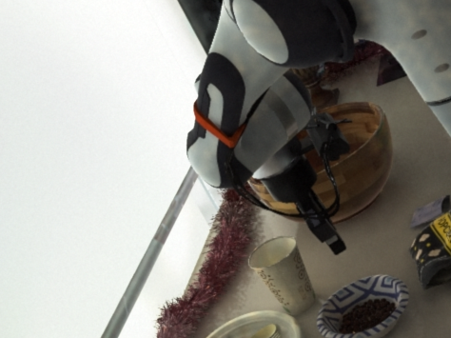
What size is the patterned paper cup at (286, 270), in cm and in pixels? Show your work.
True size: about 13.5 cm
Edge pixels: (264, 242), (313, 304)
Size in the image = sqrt((313 - 264)^2 + (304 - 242)^2) = 79 px
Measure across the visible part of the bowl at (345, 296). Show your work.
True size: about 14.9 cm
Edge pixels: (320, 332), (408, 289)
Size in the image = sqrt((408 - 320)^2 + (332 - 289)^2) = 98 px
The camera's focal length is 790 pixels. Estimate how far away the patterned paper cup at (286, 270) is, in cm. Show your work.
Distance = focal length * true size / size in the image = 790 * 13.5 / 79 = 135.0 cm
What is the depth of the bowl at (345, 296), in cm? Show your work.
Distance = focal length * true size / size in the image = 790 * 14.9 / 98 = 120.1 cm
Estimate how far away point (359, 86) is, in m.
2.10
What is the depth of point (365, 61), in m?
2.24
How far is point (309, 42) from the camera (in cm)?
62.0
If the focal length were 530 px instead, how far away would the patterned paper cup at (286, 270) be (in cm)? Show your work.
Distance = focal length * true size / size in the image = 530 * 13.5 / 79 = 90.6 cm
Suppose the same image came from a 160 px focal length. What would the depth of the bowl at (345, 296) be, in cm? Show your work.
Distance = focal length * true size / size in the image = 160 * 14.9 / 98 = 24.3 cm
